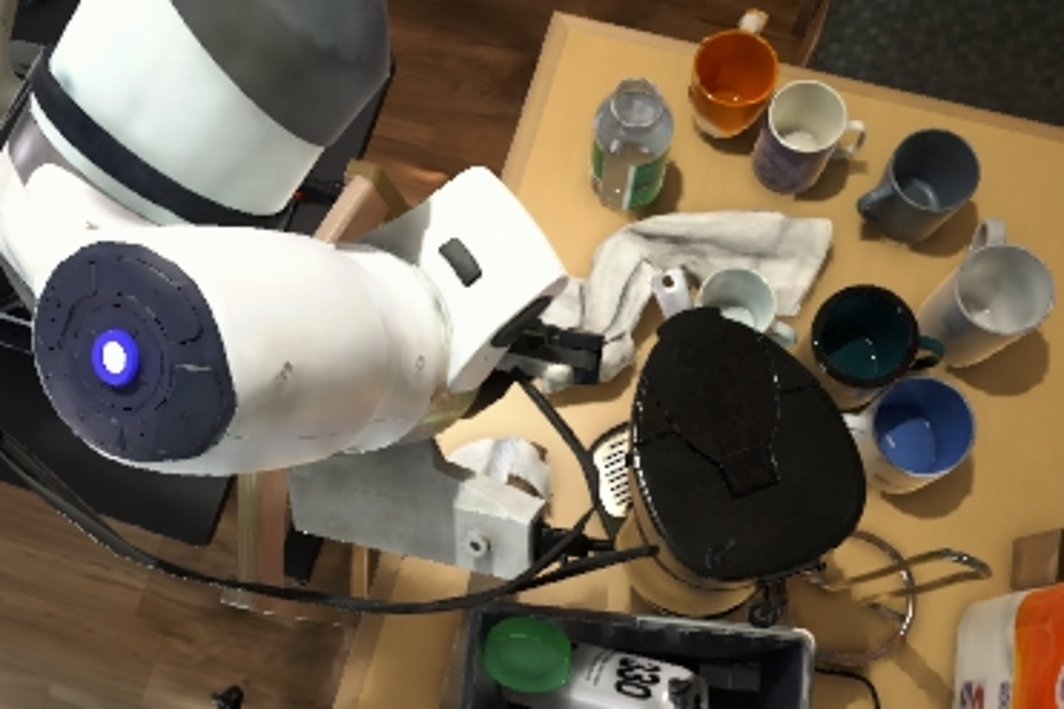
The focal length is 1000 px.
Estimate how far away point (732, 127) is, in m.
1.050
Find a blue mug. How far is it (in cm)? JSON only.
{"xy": [899, 440], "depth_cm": 102.1}
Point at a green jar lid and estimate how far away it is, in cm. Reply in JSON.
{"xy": [532, 650], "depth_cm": 68.4}
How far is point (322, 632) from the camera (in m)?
1.791
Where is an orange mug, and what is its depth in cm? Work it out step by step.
Location: (727, 87)
Endpoints: (697, 53), (772, 91)
Apparent size = sqrt((772 - 697)**2 + (91 - 53)**2) = 84 px
Actual size ~ 8.9 cm
Depth = focal length * actual size / apparent size = 1000 * 8.9 / 84 = 106.0 cm
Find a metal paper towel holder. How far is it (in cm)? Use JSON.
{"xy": [907, 564], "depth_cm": 76.8}
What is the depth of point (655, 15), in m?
1.987
